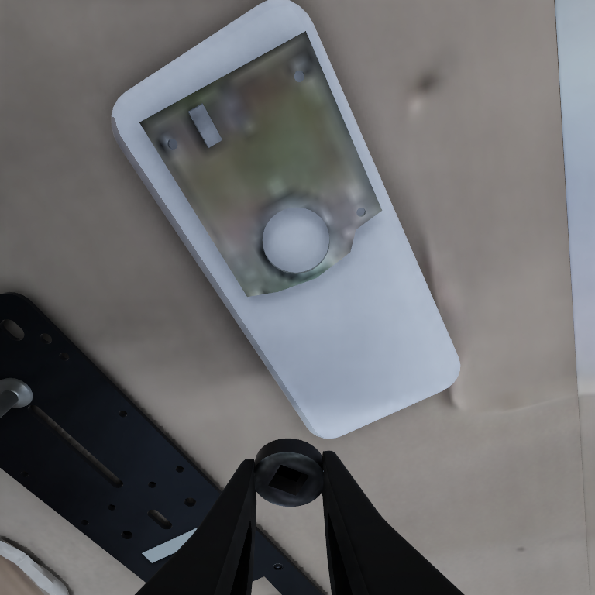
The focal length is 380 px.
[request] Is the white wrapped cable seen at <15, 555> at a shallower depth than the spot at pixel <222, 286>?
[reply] Nope
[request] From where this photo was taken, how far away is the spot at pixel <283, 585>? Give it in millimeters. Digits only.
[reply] 212
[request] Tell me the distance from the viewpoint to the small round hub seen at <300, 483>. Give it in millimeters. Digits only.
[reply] 105
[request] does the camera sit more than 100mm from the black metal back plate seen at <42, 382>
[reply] Yep
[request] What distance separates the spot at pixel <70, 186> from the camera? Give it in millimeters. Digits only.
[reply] 135
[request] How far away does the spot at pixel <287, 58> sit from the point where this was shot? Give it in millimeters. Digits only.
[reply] 97
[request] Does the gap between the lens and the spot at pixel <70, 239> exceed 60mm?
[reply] Yep
